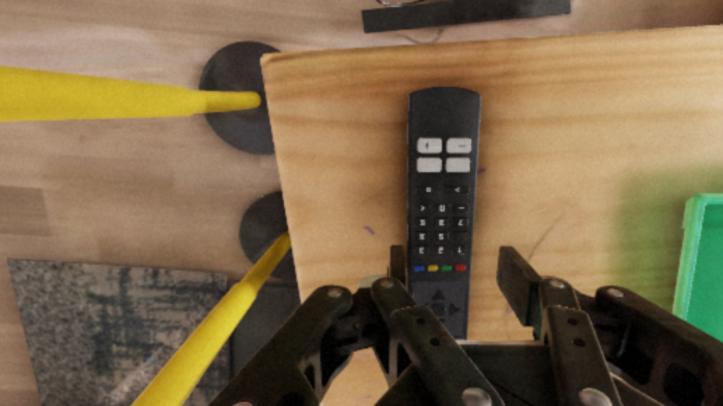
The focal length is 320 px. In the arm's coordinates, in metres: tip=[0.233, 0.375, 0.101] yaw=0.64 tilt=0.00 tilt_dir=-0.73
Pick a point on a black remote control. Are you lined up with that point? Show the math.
Black remote control: at (439, 153)
Where the gripper would land: (446, 251)
Offset right in the picture ≈ -0.006 m
Offset up in the picture ≈ 0.053 m
Picture right, in the arm's axes = (cos(yaw), sin(yaw)) = (cos(0.64), sin(0.64)) = (0.802, 0.597)
Picture up, in the arm's axes = (-sin(yaw), cos(yaw)) = (-0.597, 0.802)
Move = offset right × picture right + offset up × picture up = -0.006 × (0.802, 0.597) + 0.053 × (-0.597, 0.802) = (-0.036, 0.039) m
Goal = tip + move = (0.233, 0.375) + (-0.036, 0.039) = (0.197, 0.414) m
Length of the move = √((-0.036)² + 0.039²) = 0.053 m
Lined up (within 0.02 m)? 0.053 ≥ 0.02, so no
